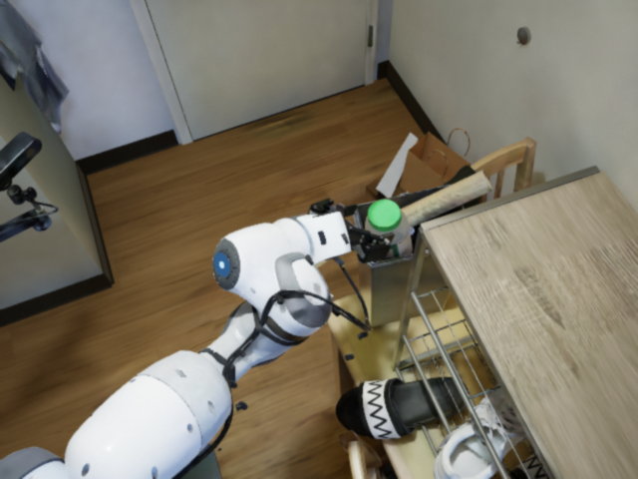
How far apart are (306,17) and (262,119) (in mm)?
554

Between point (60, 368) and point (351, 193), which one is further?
point (351, 193)

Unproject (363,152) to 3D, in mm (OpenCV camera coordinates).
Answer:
(201, -396, 2711)

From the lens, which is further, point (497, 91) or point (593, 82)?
point (497, 91)

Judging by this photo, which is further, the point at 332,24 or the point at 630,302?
the point at 332,24

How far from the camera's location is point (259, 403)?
2.138 metres

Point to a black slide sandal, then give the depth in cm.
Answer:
(399, 409), 133.6 cm

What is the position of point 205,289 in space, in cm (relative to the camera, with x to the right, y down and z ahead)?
(-45.1, 20.1, 238.1)

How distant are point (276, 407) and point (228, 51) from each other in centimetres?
142.2

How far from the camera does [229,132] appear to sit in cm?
280.3

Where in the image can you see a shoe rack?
(576, 357)

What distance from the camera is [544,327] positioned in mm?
794

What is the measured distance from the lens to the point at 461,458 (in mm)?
1069

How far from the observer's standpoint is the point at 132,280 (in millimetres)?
2415

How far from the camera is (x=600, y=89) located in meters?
1.573

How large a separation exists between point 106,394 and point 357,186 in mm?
1312

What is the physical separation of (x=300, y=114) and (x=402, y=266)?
1.781 m

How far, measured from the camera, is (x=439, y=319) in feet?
4.842

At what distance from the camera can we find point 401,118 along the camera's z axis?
2.807 meters
